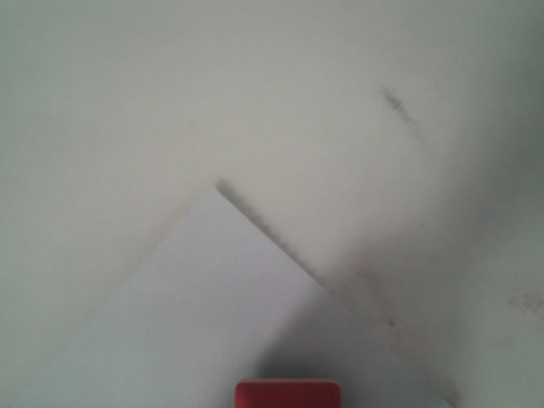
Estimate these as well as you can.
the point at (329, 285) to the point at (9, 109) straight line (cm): 8.6
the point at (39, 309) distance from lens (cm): 16.0
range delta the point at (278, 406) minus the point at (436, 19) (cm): -3.6
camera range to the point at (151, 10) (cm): 17.2
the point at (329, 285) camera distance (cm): 16.2
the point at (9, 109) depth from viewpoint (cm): 16.7
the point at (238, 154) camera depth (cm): 16.6
